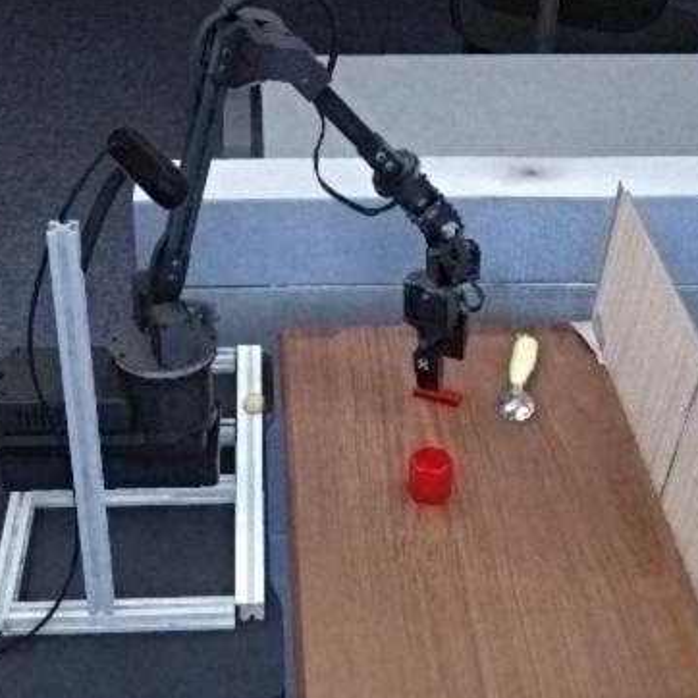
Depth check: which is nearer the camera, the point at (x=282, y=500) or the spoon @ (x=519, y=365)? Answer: the spoon @ (x=519, y=365)
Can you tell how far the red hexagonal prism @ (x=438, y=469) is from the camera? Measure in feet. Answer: approx. 4.2 feet
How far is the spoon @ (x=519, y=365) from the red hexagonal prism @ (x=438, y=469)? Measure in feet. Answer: approx. 0.8 feet
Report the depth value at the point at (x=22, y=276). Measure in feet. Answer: approx. 10.0 feet
